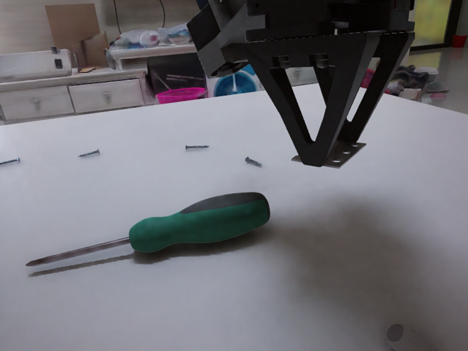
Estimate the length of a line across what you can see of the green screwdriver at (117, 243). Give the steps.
Actual size ≈ 18.1 cm
Edge pixels: (27, 266), (269, 205)
Apparent size = sqrt((269 - 27)^2 + (266 - 205)^2) = 250 px
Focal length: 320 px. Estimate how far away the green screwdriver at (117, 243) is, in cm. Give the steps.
Distance from the camera = focal length * actual size / apparent size = 320 * 18.1 / 250 = 23.2 cm
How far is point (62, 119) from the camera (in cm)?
65.3
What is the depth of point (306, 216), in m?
0.28
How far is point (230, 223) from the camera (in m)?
0.24
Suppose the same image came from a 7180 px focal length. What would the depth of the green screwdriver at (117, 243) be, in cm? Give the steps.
Distance from the camera = focal length * actual size / apparent size = 7180 * 18.1 / 250 = 519.8 cm
